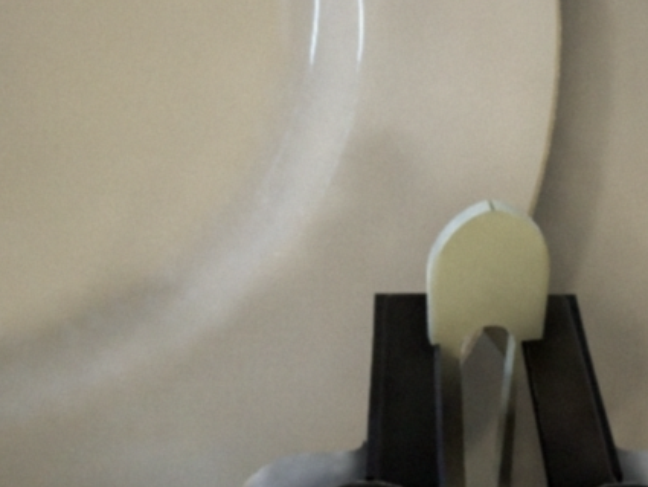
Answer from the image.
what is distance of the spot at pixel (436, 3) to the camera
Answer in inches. 8.6 in.
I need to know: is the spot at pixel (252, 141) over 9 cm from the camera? yes
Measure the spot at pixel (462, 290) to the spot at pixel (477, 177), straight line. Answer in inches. Straight line: 3.3 in.
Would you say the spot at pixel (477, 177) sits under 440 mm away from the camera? yes
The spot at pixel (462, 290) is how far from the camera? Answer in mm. 133 mm.
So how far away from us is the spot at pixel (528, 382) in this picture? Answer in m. That's 0.131 m.
